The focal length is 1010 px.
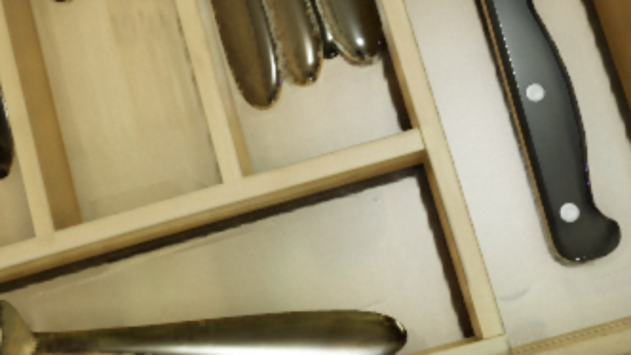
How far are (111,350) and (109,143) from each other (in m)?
0.069

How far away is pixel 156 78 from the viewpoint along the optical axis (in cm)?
33.4

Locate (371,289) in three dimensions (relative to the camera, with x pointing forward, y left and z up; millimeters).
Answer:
(320, -18, -35)

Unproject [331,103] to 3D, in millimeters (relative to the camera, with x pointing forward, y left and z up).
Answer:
(328, -5, 24)

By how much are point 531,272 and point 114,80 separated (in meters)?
0.150

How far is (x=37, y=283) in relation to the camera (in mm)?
329

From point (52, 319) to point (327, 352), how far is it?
92 millimetres

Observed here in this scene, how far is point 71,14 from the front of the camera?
33.9 centimetres

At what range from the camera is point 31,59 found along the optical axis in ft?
1.060

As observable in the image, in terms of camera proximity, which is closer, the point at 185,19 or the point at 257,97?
the point at 185,19

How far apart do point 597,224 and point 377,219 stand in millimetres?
68

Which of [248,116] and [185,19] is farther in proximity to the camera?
[248,116]

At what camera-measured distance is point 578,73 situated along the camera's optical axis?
334 millimetres

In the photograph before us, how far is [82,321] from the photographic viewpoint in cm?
32.6

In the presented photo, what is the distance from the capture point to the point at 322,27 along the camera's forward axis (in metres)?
0.328

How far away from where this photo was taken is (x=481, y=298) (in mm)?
286
